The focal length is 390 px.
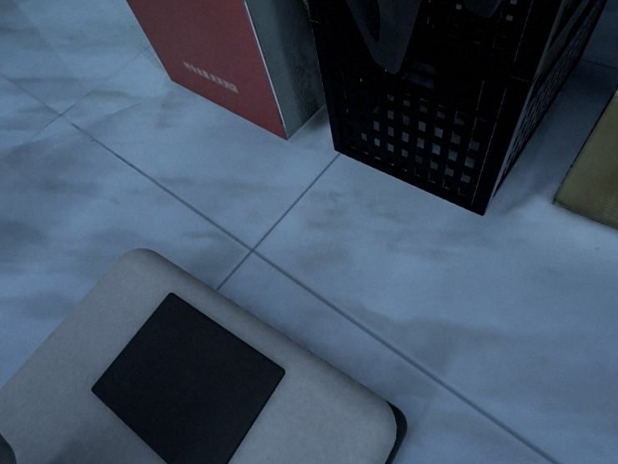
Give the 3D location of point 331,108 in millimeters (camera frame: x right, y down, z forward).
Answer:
(44, -242, 769)

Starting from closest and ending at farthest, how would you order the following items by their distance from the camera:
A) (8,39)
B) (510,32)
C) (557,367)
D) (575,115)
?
(510,32) < (557,367) < (575,115) < (8,39)

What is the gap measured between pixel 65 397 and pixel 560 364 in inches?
27.11

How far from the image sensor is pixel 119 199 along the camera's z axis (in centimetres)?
92.7

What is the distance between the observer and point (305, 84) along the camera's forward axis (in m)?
0.875

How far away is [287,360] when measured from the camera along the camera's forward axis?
471 mm

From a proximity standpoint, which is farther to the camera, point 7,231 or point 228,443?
point 7,231

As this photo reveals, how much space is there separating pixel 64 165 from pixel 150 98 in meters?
0.287

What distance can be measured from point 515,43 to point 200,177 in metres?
0.681

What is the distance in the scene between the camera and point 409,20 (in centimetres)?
13.4

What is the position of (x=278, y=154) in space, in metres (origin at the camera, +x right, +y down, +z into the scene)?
(-0.069, -0.179, 0.908)

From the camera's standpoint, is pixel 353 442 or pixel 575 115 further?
pixel 575 115

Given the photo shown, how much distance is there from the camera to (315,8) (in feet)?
1.964

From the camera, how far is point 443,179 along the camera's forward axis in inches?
28.76

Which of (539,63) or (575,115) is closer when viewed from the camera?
(539,63)

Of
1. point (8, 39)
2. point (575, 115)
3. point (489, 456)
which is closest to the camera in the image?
point (489, 456)

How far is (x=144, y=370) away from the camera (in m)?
0.488

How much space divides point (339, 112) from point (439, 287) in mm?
382

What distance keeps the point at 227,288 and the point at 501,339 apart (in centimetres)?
48.6

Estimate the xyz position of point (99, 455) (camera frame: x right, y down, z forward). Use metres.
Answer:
(-0.239, 0.255, 0.453)

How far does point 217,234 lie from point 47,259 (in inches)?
15.46

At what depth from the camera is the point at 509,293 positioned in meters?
0.654

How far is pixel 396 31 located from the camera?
0.137 metres
